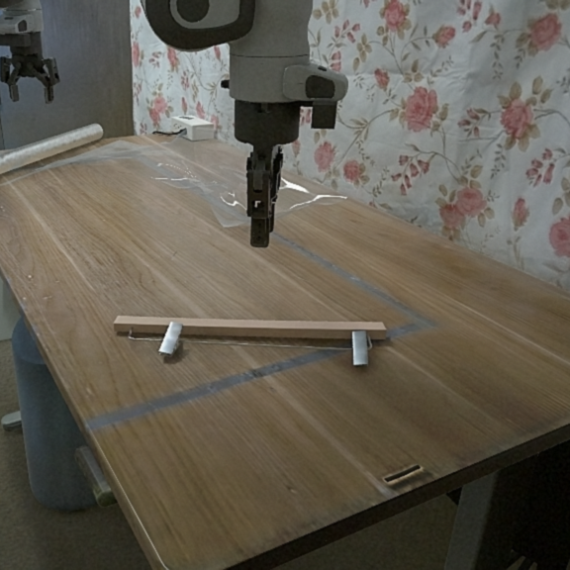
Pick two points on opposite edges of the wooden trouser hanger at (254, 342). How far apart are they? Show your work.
Actual size ≈ 29.9 cm
Edges: (129, 339), (371, 345)
Size in the image = sqrt((371 - 129)^2 + (345 - 339)^2) = 242 px
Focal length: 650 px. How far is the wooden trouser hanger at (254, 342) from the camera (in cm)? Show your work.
Distance = focal length * actual size / size in the image = 650 * 29.9 / 242 = 80.3 cm
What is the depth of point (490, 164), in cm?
109.3
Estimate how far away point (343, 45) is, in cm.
134.9
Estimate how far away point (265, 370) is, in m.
0.778
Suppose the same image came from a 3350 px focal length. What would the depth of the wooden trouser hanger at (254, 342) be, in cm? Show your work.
Distance = focal length * actual size / size in the image = 3350 * 29.9 / 242 = 413.9 cm
